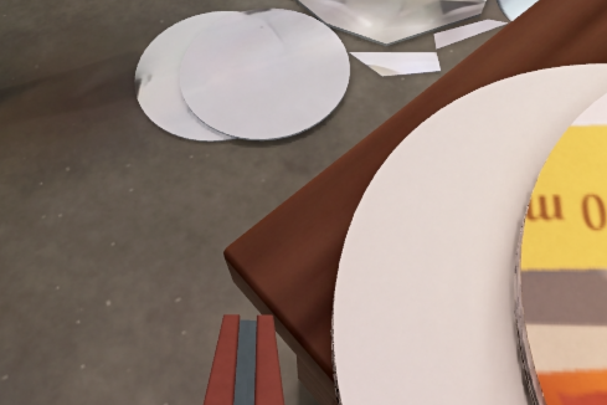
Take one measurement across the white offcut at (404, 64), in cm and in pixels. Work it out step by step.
Physical size ~ 8.7 cm
Endpoints: (365, 64), (439, 64)
Size in the image = 439 - 365 = 74 px
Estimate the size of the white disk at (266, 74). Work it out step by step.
Physical size ~ 20.3 cm
Endpoints: (179, 74), (350, 74)
Size in the image = 350 - 179 = 171 px
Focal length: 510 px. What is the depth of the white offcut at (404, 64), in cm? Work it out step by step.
Distance = focal length * physical size / size in the image = 510 * 8.7 / 74 = 60.0 cm
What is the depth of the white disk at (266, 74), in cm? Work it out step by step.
Distance = focal length * physical size / size in the image = 510 * 20.3 / 171 = 60.5 cm
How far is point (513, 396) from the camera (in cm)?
13.8
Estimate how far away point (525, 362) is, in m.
0.14
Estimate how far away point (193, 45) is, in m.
0.63
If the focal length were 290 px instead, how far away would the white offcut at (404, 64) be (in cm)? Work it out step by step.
Distance = focal length * physical size / size in the image = 290 * 8.7 / 74 = 34.1 cm
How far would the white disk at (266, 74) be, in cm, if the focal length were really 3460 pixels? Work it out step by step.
Distance = focal length * physical size / size in the image = 3460 * 20.3 / 171 = 410.7 cm
